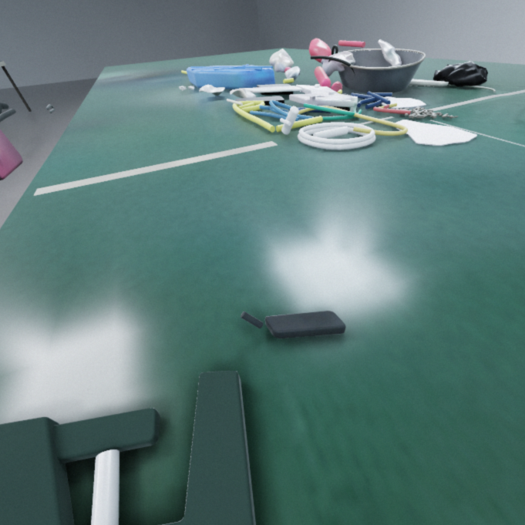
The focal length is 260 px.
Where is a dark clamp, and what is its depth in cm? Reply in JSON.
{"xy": [6, 522], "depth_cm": 8.8}
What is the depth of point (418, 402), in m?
0.118
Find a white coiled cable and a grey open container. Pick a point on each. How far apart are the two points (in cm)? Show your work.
White coiled cable: pixel (343, 129), depth: about 37.5 cm
Grey open container: pixel (378, 64), depth: about 68.1 cm
Difference in the image plane: about 39.6 cm
Depth difference = 68.1 - 37.5 = 30.6 cm
Straight-line distance = sqrt(difference in the image plane^2 + depth difference^2) = sqrt(39.6^2 + 30.6^2) = 50.0 cm
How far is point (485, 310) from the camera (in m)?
0.152
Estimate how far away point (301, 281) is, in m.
0.178
